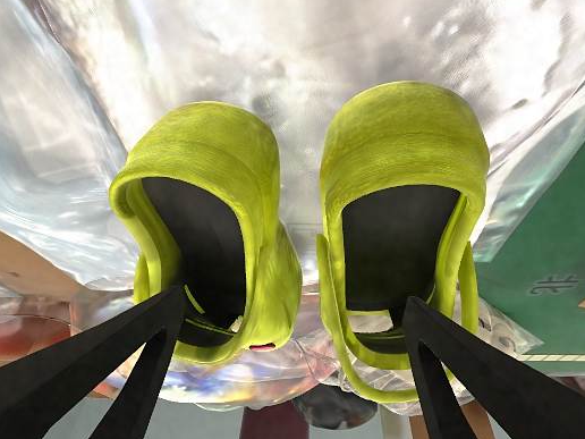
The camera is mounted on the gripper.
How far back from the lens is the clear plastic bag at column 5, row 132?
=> About 23.3 cm.
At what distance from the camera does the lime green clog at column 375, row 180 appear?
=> About 13.5 cm.
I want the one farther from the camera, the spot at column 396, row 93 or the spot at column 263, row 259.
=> The spot at column 263, row 259.
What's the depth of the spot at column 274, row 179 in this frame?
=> About 20.9 cm.
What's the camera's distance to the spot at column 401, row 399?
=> About 17.4 cm.
